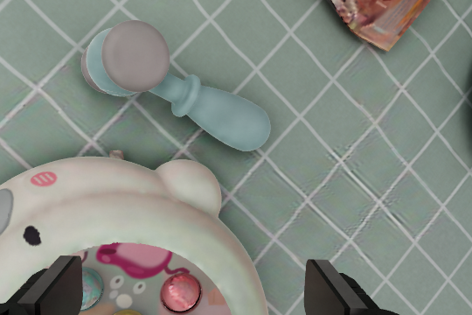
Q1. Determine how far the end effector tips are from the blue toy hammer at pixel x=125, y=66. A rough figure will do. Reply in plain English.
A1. Straight-line range from the fingertips to the blue toy hammer: 10 cm.

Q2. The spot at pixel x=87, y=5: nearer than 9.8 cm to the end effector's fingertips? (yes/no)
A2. No.

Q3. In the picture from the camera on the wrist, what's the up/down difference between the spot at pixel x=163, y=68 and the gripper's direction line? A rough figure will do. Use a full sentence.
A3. In the wrist view, the vertical jog that puts the tool tip in line with the spot at pixel x=163, y=68 is 8 cm up.

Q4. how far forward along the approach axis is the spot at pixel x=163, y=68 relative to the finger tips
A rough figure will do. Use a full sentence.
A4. Ignoring sideways offset, the spot at pixel x=163, y=68 is ahead of the fingertips along the gripper's axis by 5 cm.

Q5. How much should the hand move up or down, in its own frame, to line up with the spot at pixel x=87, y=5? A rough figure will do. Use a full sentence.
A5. The gripper's vertical error to the spot at pixel x=87, y=5, expressed in its own frame, is 13 cm up.

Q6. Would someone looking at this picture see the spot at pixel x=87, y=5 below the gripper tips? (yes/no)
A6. No.

